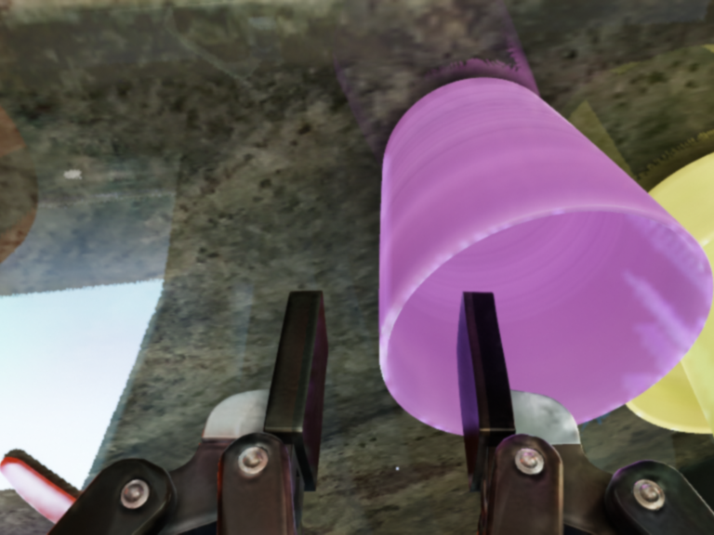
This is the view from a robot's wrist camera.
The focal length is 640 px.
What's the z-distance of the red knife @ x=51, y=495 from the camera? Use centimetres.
30.5 centimetres

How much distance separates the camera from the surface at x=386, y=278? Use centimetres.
14.5 centimetres

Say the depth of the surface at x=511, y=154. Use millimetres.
138 millimetres

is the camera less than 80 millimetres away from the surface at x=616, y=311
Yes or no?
No

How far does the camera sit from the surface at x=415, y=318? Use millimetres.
181 millimetres

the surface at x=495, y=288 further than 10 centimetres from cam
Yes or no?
Yes

